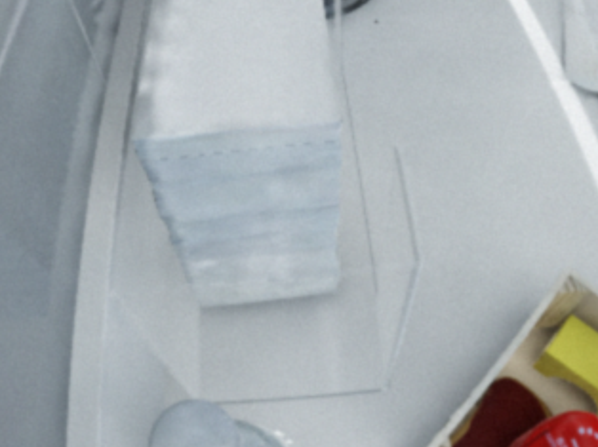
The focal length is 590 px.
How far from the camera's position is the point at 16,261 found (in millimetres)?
202

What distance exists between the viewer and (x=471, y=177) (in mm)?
404

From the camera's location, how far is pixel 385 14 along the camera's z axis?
0.50 meters

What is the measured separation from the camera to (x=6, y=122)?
0.664ft

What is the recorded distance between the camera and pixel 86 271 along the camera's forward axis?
0.27 meters

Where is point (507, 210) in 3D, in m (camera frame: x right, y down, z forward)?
(0.143, -0.009, 0.389)

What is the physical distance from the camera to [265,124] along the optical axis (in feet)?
0.74

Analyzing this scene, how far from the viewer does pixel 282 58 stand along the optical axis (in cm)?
24.4

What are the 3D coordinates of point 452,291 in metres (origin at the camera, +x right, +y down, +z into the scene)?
(0.096, 0.043, 0.360)

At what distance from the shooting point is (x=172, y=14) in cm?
26.9

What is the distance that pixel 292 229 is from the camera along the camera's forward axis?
294 millimetres
